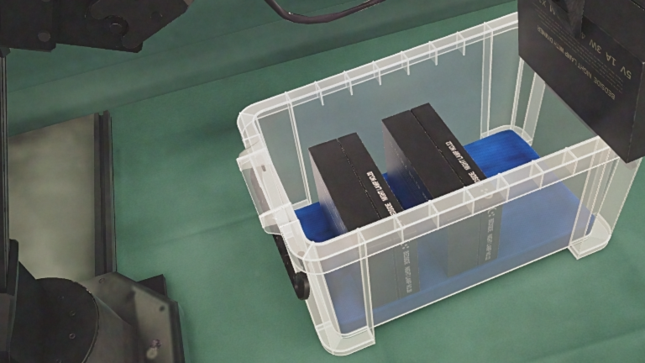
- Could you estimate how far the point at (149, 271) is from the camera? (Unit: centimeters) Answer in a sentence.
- The point at (149, 271) is at a depth of 66.9 cm.
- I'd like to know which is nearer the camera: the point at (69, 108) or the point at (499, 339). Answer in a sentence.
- In the comparison between the point at (69, 108) and the point at (499, 339), the closer to the camera is the point at (499, 339).
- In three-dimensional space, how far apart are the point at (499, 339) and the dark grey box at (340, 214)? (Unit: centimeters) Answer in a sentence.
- Measured point to point, the point at (499, 339) and the dark grey box at (340, 214) are 18.7 cm apart.
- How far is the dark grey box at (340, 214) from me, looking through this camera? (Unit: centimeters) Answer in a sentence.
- The distance between the lens and the dark grey box at (340, 214) is 54.0 cm.
